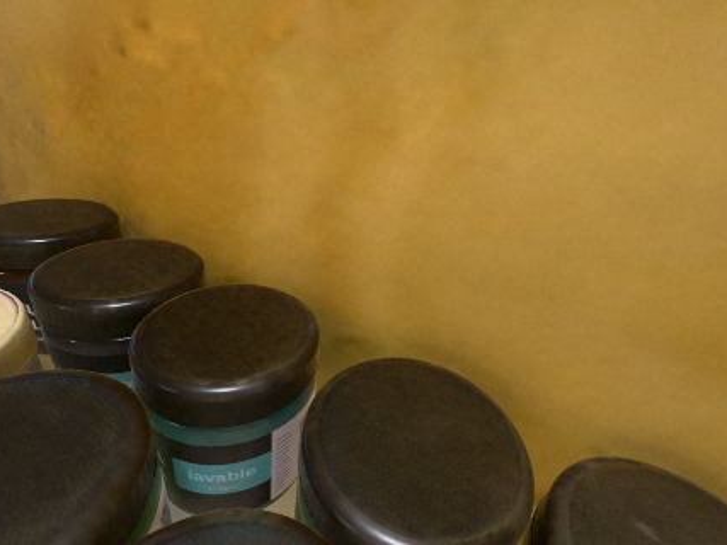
distance camera to the point at (281, 43) (mm) = 134
distance camera to the point at (630, 455) (mm) = 123
distance camera to the point at (167, 43) (mm) = 162
